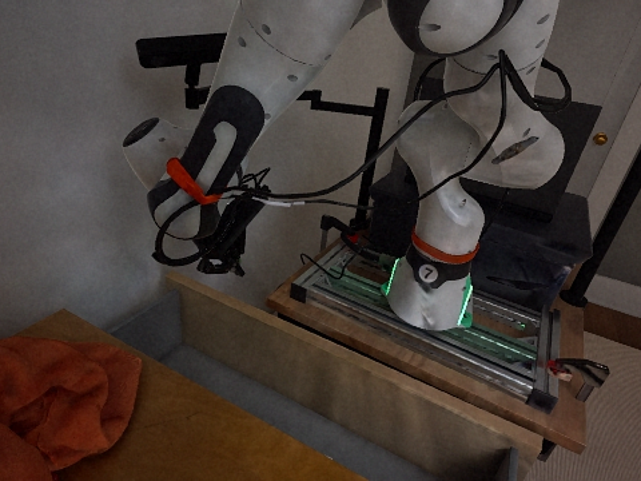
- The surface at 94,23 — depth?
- 0.658 meters
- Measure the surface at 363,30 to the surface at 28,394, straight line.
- 1.585 meters
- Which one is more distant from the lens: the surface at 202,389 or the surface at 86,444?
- the surface at 202,389
